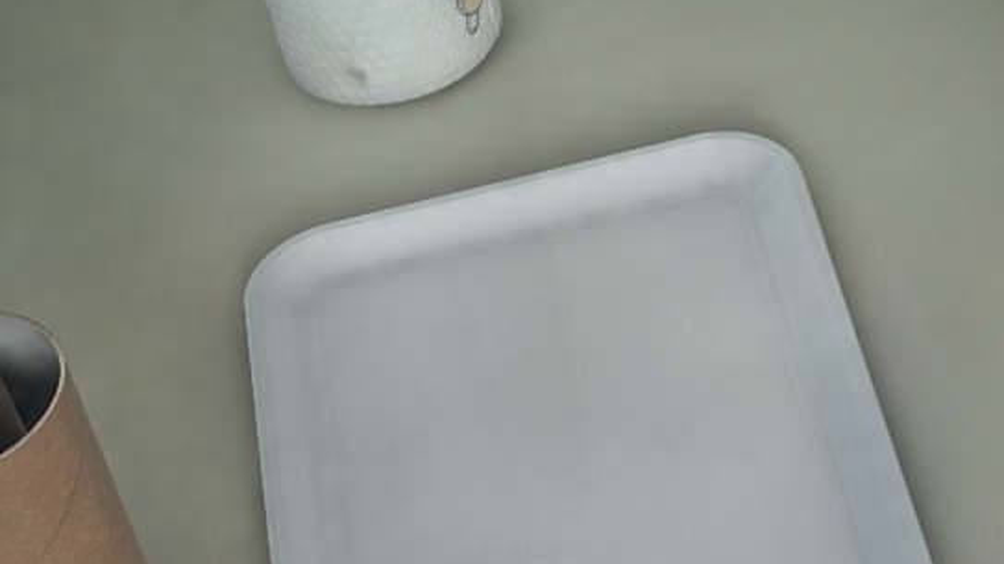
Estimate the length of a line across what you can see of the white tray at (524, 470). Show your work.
Actual size ~ 19.5 cm
Opposite edges: (268, 532), (872, 388)
Apparent size = sqrt((872 - 268)**2 + (532 - 388)**2) = 621 px
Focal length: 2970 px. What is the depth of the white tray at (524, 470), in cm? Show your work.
Depth = focal length * actual size / apparent size = 2970 * 19.5 / 621 = 93.3 cm
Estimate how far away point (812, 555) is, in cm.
89.9
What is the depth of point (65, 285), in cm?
106.1
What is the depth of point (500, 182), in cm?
105.8
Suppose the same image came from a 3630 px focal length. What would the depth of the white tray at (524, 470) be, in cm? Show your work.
Depth = focal length * actual size / apparent size = 3630 * 19.5 / 621 = 114.0 cm
